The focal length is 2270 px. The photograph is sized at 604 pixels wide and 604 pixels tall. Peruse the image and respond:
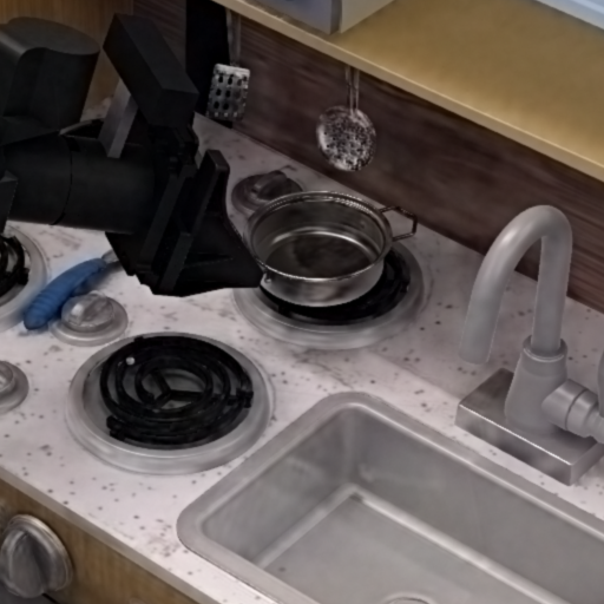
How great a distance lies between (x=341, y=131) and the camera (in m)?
1.61

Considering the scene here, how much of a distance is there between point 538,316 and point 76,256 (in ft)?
1.22

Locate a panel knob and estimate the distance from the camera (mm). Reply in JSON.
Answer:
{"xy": [30, 546], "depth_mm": 1454}

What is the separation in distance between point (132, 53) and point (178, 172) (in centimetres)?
7.8

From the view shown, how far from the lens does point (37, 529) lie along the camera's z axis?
4.763ft

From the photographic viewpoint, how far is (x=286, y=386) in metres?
1.51

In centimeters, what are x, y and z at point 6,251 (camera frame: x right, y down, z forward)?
(-20.6, -3.5, 159.1)

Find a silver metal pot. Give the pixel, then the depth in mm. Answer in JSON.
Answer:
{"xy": [355, 240], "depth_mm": 1566}

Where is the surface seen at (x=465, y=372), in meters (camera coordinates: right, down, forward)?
(0.110, 0.047, 1.530)

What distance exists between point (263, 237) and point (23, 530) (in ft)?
0.86

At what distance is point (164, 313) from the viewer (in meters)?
1.57

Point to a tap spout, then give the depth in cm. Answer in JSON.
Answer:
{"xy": [546, 308], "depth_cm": 140.7}

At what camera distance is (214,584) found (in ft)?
4.49

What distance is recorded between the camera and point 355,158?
5.289 ft

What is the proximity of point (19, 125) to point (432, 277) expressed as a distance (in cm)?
38.0

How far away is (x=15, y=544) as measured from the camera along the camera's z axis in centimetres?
144.6

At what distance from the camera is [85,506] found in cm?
142.0
